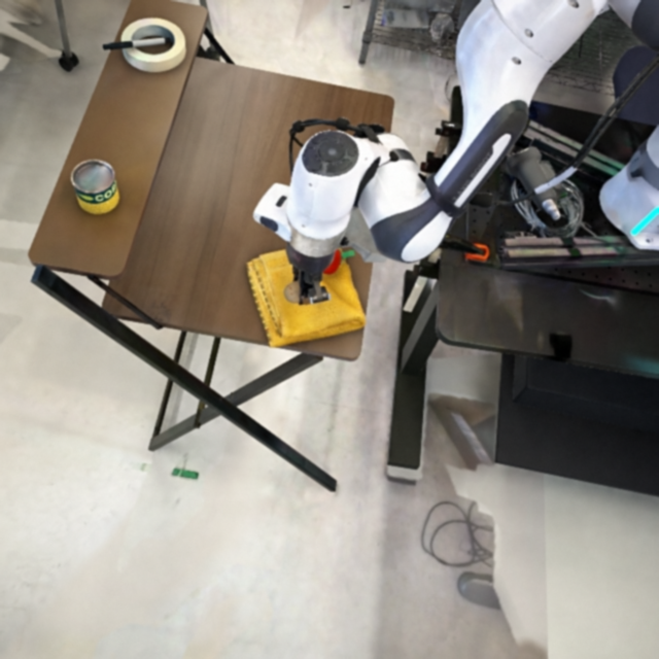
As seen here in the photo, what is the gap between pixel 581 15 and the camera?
2.603 feet

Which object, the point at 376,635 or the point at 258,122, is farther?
the point at 376,635

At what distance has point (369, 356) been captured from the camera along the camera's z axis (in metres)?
2.07

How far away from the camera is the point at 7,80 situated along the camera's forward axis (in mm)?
2379

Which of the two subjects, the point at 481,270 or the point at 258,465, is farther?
the point at 258,465

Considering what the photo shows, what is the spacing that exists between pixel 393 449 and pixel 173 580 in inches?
24.11

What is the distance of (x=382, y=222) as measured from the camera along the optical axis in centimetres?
94.6

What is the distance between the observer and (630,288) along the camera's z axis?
4.328 feet

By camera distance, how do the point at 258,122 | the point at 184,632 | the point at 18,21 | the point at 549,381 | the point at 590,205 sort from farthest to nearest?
the point at 18,21 → the point at 549,381 → the point at 184,632 → the point at 258,122 → the point at 590,205

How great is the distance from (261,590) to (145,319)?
818 mm

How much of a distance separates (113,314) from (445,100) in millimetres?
1725

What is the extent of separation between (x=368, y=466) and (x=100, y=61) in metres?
1.61

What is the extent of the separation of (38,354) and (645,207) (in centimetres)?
149.9

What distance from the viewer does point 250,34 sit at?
2.62 m

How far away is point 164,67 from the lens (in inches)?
52.73

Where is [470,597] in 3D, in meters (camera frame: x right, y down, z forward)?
(0.340, 0.649, 1.794)

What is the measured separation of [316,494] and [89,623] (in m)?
0.60

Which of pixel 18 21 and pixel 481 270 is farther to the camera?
pixel 18 21

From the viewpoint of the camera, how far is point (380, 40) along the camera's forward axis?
269.0 centimetres

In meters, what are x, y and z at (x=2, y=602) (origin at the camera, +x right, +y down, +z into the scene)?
(-0.732, 0.612, 1.660)

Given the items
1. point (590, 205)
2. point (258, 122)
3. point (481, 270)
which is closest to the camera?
point (481, 270)

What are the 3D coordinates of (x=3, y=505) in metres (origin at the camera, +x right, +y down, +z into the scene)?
(-0.773, 0.417, 1.760)

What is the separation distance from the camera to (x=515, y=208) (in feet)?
4.49
